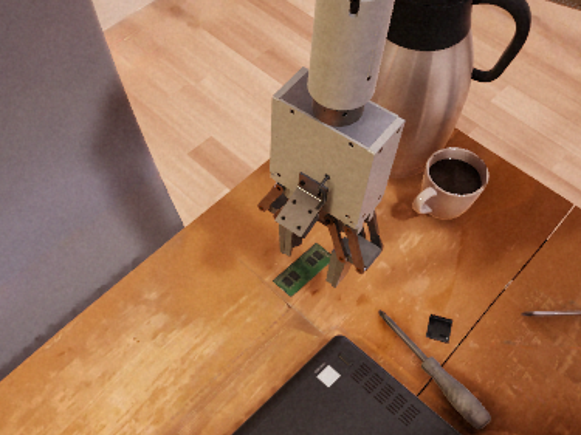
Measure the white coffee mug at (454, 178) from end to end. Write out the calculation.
Physical size ≈ 7.7 cm
Edges: (441, 218), (464, 150)
Size in pixels = √((464 − 441)² + (218 − 150)²) = 72 px
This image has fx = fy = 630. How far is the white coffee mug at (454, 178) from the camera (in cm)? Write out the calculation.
Distance from the camera = focal length × physical size ÷ size in pixels = 630 × 7.7 ÷ 72 = 67.4 cm
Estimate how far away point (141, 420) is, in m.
0.615
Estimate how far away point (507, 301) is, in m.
0.671
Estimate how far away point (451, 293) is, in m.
0.676
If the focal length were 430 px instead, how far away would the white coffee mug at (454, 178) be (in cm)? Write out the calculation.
Distance from the camera = focal length × physical size ÷ size in pixels = 430 × 7.7 ÷ 72 = 46.0 cm
